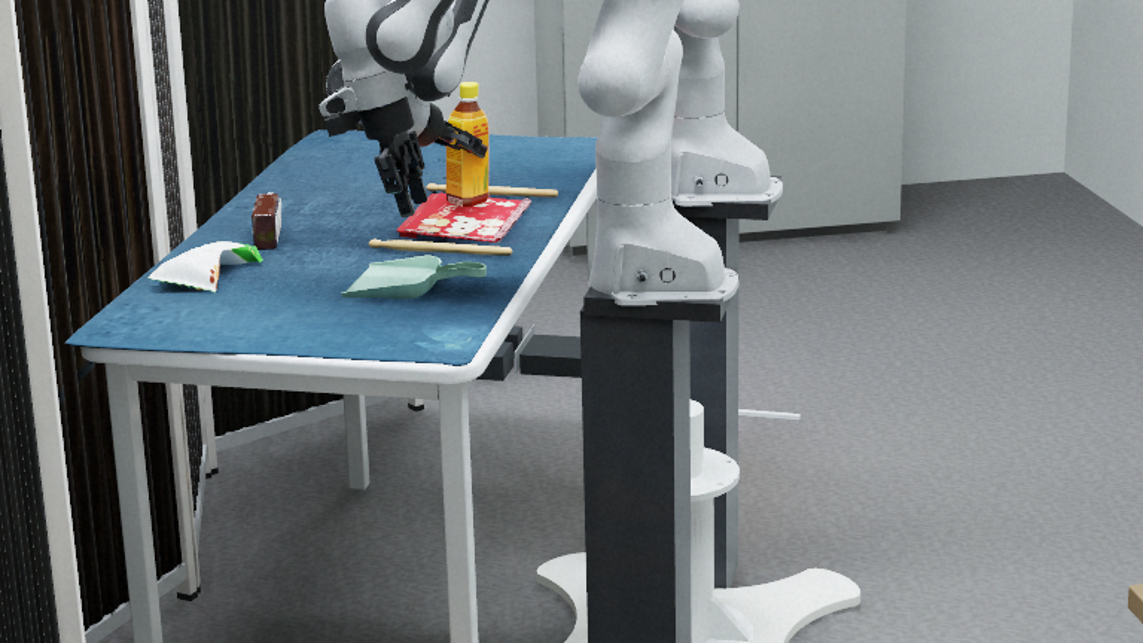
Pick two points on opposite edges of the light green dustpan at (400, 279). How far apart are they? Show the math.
Real size: about 21.1 cm
Opposite edges: (351, 286), (486, 267)
Size in the image = sqrt((486 - 351)^2 + (286 - 267)^2) = 136 px
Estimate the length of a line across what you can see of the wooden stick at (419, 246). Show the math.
Real size: about 23.6 cm
Opposite edges: (369, 243), (511, 252)
Size in the image = sqrt((511 - 369)^2 + (252 - 243)^2) = 142 px
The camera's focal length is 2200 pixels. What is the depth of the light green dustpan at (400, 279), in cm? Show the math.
Distance = focal length * real size / size in the image = 2200 * 21.1 / 136 = 341.3 cm
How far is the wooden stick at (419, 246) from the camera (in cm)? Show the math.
Distance = focal length * real size / size in the image = 2200 * 23.6 / 142 = 365.6 cm
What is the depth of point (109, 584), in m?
3.76
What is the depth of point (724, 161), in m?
3.67
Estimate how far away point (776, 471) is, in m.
4.46
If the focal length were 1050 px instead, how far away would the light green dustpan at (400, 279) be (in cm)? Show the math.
Distance = focal length * real size / size in the image = 1050 * 21.1 / 136 = 162.9 cm
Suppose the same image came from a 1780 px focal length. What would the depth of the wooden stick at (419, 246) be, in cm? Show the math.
Distance = focal length * real size / size in the image = 1780 * 23.6 / 142 = 295.8 cm
